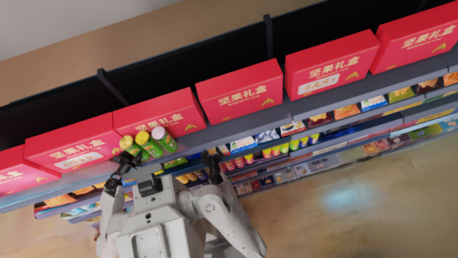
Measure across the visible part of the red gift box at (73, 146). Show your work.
Physical size ~ 48.4 cm
Opposite edges: (30, 161), (118, 132)
Size in pixels = sqrt((118 - 30)**2 + (161 - 132)**2) = 93 px
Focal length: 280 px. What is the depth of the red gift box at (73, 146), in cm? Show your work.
Distance = focal length * physical size / size in pixels = 280 * 48.4 / 93 = 145.7 cm
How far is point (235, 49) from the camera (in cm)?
149.9
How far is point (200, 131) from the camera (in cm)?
160.7
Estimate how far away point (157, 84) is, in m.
1.579
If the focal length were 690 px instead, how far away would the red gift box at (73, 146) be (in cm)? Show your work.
Distance = focal length * physical size / size in pixels = 690 * 48.4 / 93 = 359.1 cm
